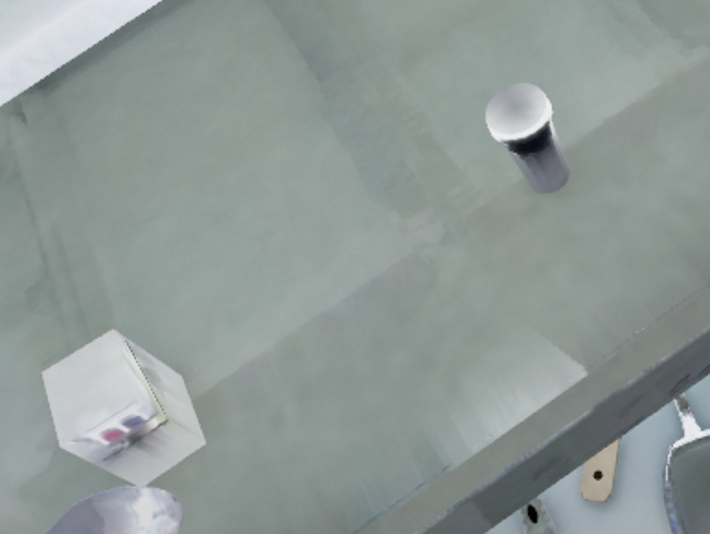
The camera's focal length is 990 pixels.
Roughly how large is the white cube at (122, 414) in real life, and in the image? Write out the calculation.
Actual size ~ 8.4 cm
Endpoints: (81, 348), (160, 474)
Apparent size = sqrt((160 - 81)**2 + (474 - 348)**2) = 149 px
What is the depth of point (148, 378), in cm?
53.1
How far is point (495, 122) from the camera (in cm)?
52.3
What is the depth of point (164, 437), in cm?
52.8
